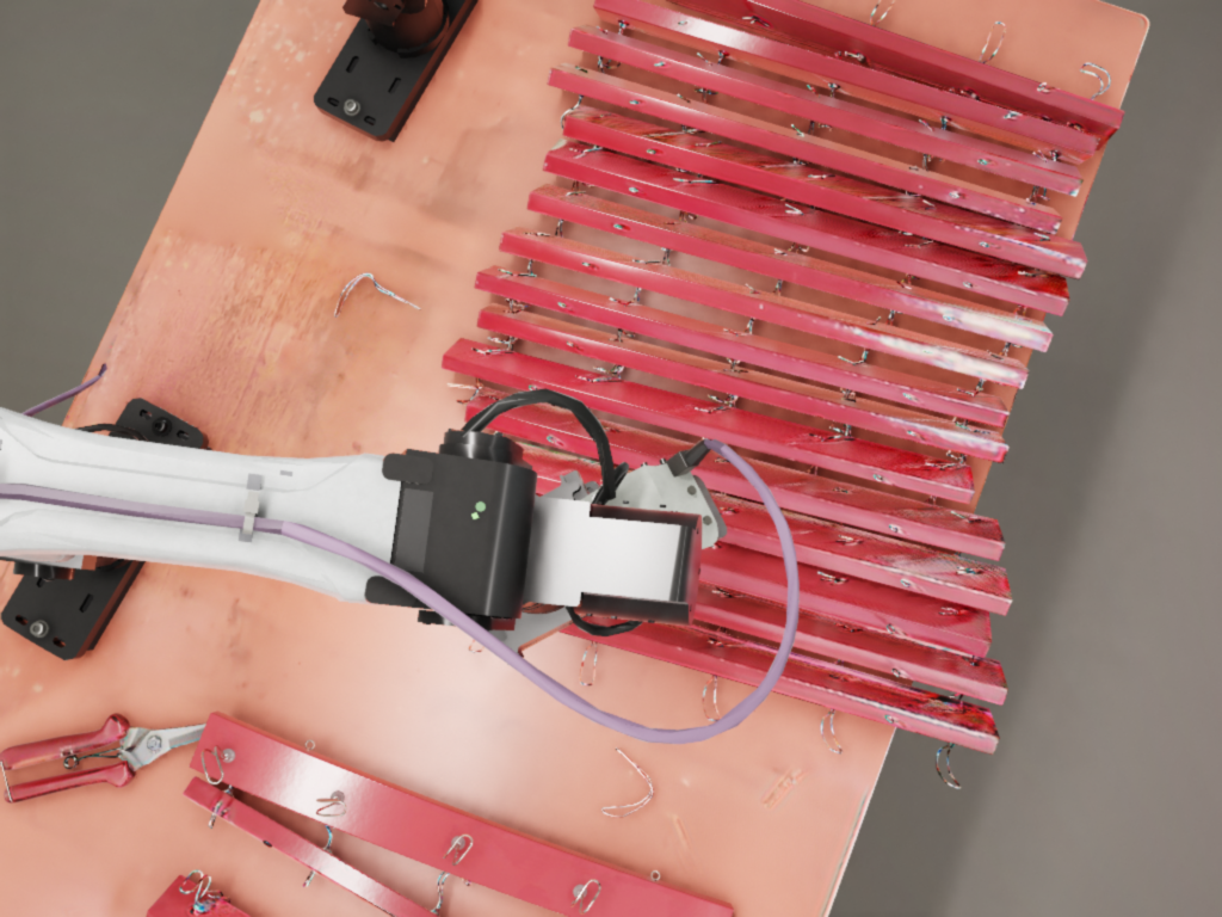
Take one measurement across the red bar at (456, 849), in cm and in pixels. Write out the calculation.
Real span ≈ 4.3 cm
Opposite edges: (448, 872), (470, 813)
Span in pixels = sqrt((470 - 448)^2 + (872 - 813)^2) = 63 px
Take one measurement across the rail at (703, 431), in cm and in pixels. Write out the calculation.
Real span ≈ 40.3 cm
Opposite edges: (441, 366), (971, 499)
Span in pixels = sqrt((971 - 441)^2 + (499 - 366)^2) = 546 px
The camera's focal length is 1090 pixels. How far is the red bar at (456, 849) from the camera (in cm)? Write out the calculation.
Distance from the camera = focal length * real span / span in pixels = 1090 * 4.3 / 63 = 74.4 cm
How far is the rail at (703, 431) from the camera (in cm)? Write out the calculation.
Distance from the camera = focal length * real span / span in pixels = 1090 * 40.3 / 546 = 80.5 cm
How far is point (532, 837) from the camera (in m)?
0.794
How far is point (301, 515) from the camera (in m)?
0.445
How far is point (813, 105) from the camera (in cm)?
83.3
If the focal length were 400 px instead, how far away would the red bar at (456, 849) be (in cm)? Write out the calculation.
Distance from the camera = focal length * real span / span in pixels = 400 * 4.3 / 63 = 27.3 cm
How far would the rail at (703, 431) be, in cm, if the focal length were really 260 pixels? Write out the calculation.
Distance from the camera = focal length * real span / span in pixels = 260 * 40.3 / 546 = 19.2 cm
